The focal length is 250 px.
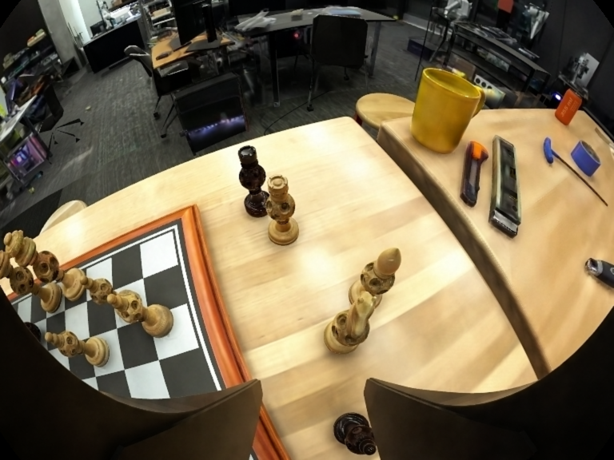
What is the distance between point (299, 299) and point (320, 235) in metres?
0.068

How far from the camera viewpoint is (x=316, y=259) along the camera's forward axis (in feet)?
0.777

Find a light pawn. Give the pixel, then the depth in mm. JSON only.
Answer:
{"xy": [73, 346], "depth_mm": 120}

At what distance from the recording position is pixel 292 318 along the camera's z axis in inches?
8.14

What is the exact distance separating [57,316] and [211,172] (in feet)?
0.855

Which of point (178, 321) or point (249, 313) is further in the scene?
point (249, 313)

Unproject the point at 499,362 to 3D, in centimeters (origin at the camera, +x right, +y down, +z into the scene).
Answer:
(18.8, 13.0, 17.3)

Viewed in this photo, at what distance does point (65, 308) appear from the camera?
0.175 meters

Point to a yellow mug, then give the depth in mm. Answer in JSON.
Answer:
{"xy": [449, 119], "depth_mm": 270}

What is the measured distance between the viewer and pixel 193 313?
0.187 m

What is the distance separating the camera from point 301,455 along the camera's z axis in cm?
14.3

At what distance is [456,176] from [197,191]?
13.37 inches

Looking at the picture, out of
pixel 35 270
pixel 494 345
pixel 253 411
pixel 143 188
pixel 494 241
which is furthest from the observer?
pixel 143 188

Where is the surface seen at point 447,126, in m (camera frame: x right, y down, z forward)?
(0.185, -0.137, 0.279)

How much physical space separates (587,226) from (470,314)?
0.375m

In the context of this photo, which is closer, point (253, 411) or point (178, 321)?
point (253, 411)

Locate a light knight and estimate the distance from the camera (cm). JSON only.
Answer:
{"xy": [348, 333], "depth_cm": 14.4}

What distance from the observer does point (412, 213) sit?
0.266 meters

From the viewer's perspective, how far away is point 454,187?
0.289 m

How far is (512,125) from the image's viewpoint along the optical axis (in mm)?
403
